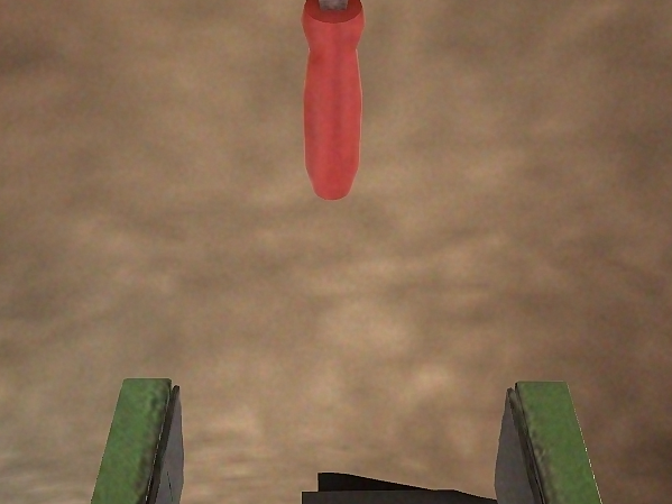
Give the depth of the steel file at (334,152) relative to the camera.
That's 234 mm.
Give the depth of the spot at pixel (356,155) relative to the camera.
That's 240 mm.
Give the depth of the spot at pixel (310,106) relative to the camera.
That's 225 mm.
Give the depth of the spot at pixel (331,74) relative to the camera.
That's 215 mm.
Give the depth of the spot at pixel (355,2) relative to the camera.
That's 208 mm.
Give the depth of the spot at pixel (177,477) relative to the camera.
That's 129 mm.
